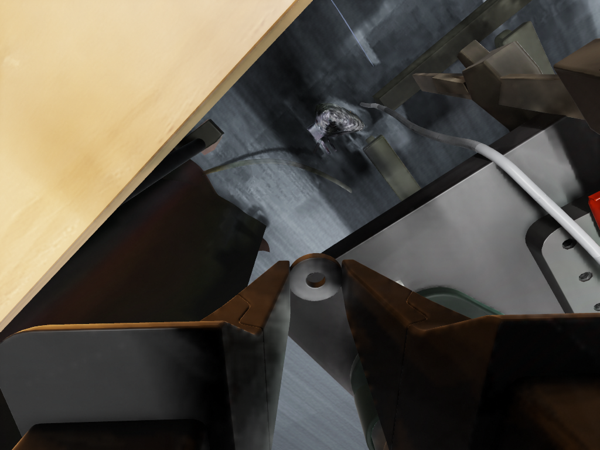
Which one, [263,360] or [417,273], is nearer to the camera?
[263,360]

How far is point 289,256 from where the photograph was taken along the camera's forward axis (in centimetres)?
118.6

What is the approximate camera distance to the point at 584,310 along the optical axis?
167 mm

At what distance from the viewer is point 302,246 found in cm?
116.1

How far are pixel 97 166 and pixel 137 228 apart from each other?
0.626 m

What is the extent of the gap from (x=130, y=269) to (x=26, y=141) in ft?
1.801

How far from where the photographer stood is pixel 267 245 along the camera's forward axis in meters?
1.161

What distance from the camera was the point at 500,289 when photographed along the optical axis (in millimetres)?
178

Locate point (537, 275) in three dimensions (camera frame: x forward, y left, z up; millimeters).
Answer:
(172, -138, -29)

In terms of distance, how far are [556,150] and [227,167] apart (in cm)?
95.4

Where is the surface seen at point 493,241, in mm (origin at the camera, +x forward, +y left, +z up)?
(164, -107, -9)

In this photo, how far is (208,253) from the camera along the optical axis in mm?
811

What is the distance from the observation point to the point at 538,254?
15.7cm

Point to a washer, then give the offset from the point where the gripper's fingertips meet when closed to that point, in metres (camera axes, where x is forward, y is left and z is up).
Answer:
(327, 262), offset (-0.006, -0.006, 0.005)

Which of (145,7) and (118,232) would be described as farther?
(118,232)

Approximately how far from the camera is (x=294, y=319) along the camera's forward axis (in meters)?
0.199

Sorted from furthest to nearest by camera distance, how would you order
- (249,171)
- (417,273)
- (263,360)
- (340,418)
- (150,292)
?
(340,418), (249,171), (150,292), (417,273), (263,360)
